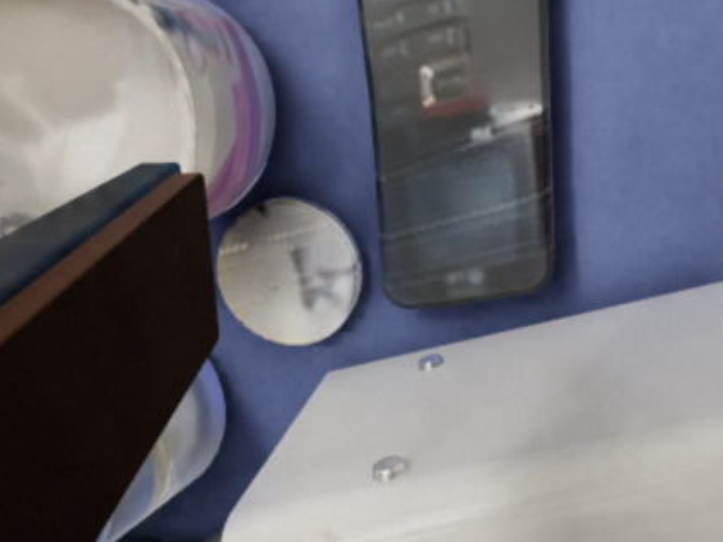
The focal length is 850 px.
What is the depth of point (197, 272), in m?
0.09
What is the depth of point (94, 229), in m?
0.07
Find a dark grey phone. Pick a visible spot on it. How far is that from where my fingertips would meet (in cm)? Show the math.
Where the fingertips would meet: pixel (465, 240), depth ≈ 9.9 cm
Dark grey phone: pixel (484, 219), depth ≈ 22.4 cm
Forward = object depth - fingertip depth = 22.4 - 9.9 = 12.5 cm
Right of the fingertips ≈ 1.2 cm
Down from the fingertips ≈ 0.0 cm
Straight-line distance = √(forward² + right² + down²) = √(12.5² + 1.2² + 0.0²) = 12.6 cm
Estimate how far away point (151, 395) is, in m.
0.08
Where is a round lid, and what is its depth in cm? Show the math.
Pixel: (301, 298)
Edges: (237, 218), (342, 323)
Size in the image = √((342 - 237)² + (323 - 218)²) = 148 px
Physical size ≈ 4.3 cm
Depth = focal length · physical size / size in the image = 850 · 4.3 / 148 = 24.7 cm
